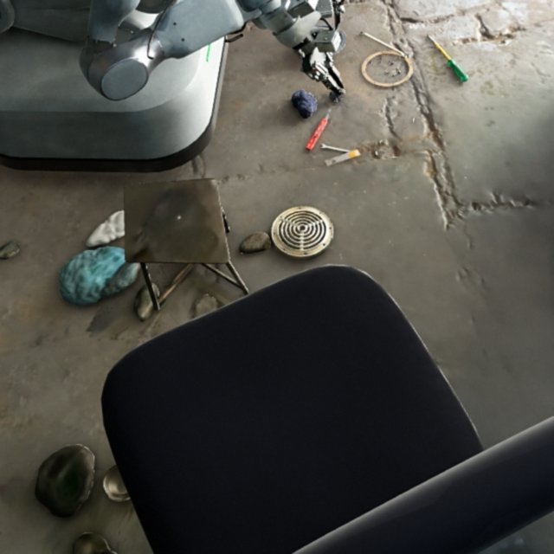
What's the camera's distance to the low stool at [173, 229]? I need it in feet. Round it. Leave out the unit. 5
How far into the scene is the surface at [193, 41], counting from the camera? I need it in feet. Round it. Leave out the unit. 5
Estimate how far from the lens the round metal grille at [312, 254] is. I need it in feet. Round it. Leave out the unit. 6
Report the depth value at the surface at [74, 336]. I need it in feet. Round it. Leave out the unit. 5
